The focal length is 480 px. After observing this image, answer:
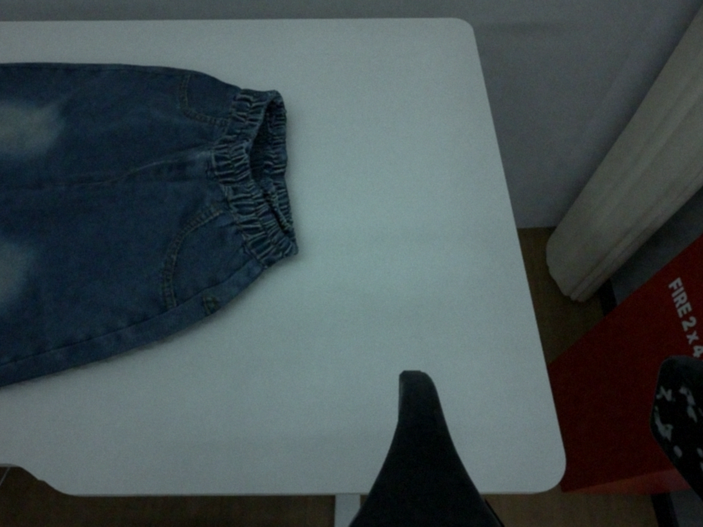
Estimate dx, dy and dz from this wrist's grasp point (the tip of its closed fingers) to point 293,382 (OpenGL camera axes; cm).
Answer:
(-9.6, -7.0, -29.7)

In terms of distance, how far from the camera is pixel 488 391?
0.41 metres

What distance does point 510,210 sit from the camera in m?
0.51

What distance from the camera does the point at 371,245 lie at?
0.49 metres

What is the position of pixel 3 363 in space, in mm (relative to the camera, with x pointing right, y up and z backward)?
(-300, -86, -404)

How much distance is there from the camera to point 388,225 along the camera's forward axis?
0.50 metres

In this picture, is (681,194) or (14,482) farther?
(14,482)

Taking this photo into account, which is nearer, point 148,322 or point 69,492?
point 69,492

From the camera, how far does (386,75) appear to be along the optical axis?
61.6 centimetres

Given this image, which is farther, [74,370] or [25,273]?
[25,273]

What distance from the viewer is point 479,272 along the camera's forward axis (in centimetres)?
47.2

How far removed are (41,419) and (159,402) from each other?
9.7cm

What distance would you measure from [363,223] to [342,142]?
4.55 inches

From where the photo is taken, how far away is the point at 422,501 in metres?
0.06

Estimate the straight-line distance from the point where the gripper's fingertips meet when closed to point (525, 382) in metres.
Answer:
0.33

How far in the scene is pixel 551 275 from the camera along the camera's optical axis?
1.27m

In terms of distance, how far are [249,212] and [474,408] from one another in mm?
277

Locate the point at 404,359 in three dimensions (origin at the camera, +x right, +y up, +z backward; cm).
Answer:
(4.6, -8.5, -42.7)

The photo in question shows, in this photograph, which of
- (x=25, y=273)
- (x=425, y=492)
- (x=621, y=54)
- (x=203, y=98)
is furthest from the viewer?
(x=621, y=54)

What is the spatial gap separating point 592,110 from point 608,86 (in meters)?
0.06

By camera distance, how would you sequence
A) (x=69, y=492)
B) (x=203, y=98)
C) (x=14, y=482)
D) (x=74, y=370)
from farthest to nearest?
(x=14, y=482) → (x=203, y=98) → (x=74, y=370) → (x=69, y=492)

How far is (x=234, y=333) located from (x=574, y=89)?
811 millimetres

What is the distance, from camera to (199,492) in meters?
0.37

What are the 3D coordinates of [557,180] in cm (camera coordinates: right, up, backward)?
(48.8, 19.7, -115.2)

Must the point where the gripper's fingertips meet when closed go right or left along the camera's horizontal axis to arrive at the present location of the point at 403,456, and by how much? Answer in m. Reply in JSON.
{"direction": "left", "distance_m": 0.038}

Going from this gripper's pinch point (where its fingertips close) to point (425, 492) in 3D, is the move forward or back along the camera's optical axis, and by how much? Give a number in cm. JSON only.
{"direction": "back", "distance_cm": 5.2}

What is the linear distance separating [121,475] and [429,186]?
39.7cm
